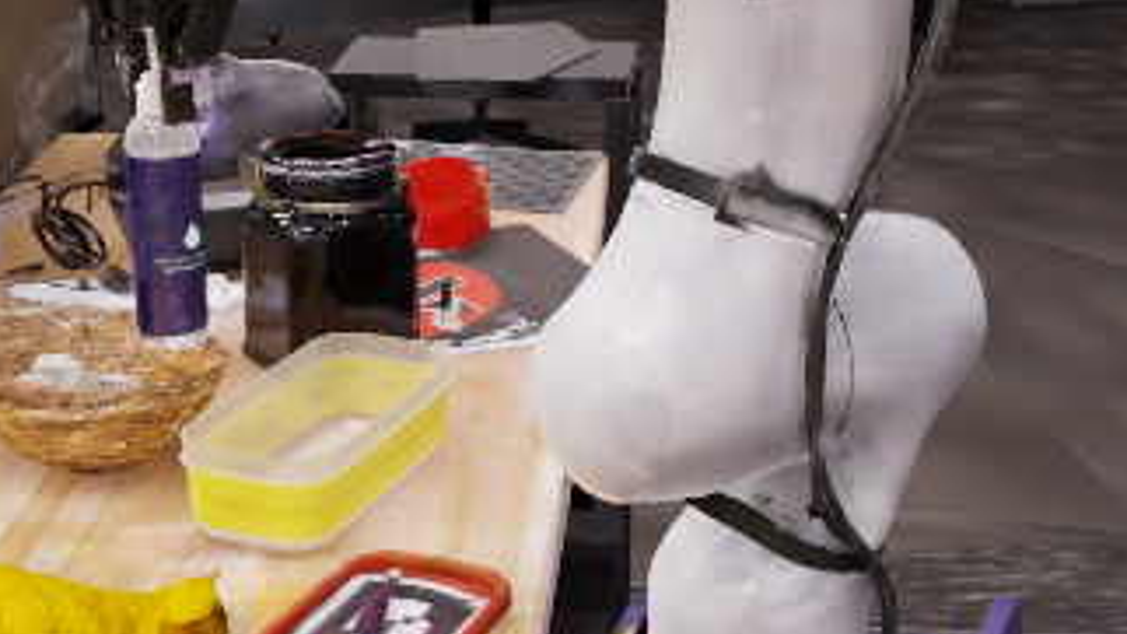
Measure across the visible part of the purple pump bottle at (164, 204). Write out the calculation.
Physical size: about 19.9 cm
Edge pixels: (156, 46), (173, 350)
Apparent size = sqrt((173 - 156)^2 + (350 - 46)^2) = 304 px
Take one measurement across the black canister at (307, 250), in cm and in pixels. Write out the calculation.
Physical size: about 14.0 cm
Edge pixels: (241, 250), (419, 250)
Apparent size = 419 - 241 = 178 px
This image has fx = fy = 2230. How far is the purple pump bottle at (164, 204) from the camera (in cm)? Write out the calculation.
Depth = focal length * physical size / apparent size = 2230 * 19.9 / 304 = 146.0 cm
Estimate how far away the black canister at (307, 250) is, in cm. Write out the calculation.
Depth = focal length * physical size / apparent size = 2230 * 14.0 / 178 = 175.4 cm
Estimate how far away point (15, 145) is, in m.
2.293
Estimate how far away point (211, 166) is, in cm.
217.1
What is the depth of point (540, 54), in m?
2.915
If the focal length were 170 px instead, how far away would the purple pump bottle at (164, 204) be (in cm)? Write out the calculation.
Depth = focal length * physical size / apparent size = 170 * 19.9 / 304 = 11.1 cm
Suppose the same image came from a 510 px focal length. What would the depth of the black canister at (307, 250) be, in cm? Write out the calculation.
Depth = focal length * physical size / apparent size = 510 * 14.0 / 178 = 40.1 cm
